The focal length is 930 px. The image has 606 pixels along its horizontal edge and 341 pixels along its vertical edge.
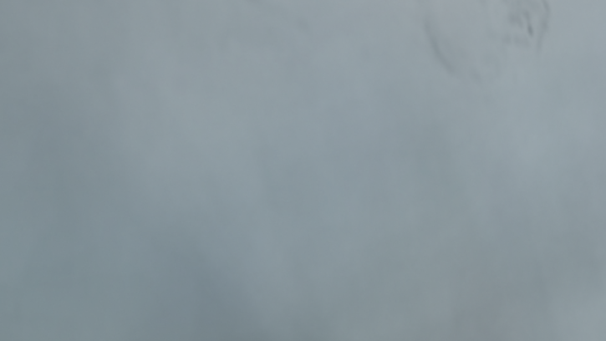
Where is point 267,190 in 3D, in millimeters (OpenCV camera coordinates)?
(-11, 6, 290)

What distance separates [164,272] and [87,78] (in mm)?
57

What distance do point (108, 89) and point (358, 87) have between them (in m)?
0.10

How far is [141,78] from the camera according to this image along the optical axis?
10.42 inches

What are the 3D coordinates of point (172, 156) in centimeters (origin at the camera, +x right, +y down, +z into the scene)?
(-3.7, -0.4, 26.7)

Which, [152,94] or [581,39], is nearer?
[152,94]

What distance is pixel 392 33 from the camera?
34.5cm

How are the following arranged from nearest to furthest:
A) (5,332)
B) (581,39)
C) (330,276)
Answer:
(5,332) < (330,276) < (581,39)

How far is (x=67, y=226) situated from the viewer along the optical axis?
24.1 cm

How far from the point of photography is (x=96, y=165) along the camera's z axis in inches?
9.84

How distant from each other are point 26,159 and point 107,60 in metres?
0.04

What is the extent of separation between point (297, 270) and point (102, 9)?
9.9 centimetres

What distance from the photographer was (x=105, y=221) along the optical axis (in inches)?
9.80

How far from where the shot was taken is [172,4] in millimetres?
277

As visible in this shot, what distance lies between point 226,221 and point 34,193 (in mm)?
61

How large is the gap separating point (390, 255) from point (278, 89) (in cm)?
7.2

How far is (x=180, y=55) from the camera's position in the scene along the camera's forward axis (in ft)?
0.90

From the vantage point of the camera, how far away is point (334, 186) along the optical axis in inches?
12.21

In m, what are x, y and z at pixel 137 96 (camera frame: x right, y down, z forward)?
(-0.047, -0.021, 0.263)

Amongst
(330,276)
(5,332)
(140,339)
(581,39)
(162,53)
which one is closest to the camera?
(5,332)

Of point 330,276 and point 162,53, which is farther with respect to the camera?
point 330,276

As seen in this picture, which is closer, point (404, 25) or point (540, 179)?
point (404, 25)

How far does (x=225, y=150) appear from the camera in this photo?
11.06 inches
